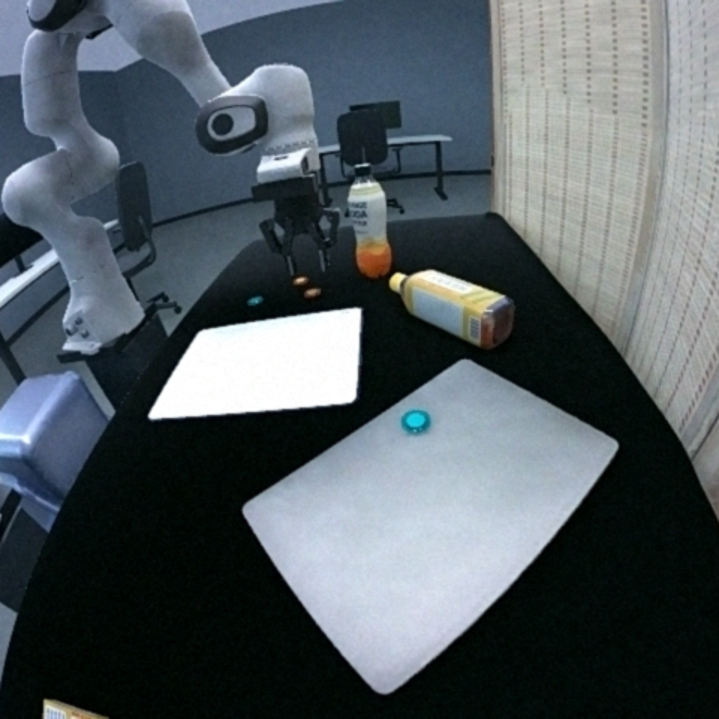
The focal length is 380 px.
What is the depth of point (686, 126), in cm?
36.2
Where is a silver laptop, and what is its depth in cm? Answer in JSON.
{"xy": [516, 472], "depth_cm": 31.4}
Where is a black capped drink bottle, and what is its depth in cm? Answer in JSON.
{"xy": [366, 228], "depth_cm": 62.4}
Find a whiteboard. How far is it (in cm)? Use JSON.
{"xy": [283, 349], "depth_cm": 51.6}
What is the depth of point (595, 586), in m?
0.232
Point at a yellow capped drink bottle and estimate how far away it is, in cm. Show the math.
Pixel: (435, 292)
Edge pixels: (444, 329), (466, 281)
Apparent span = sqrt((466 - 444)**2 + (329 - 281)**2) = 53 px
True span ~ 7.2 cm
Distance = focal length * true span / apparent span = 380 * 7.2 / 53 = 51.6 cm
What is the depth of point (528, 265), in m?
0.698
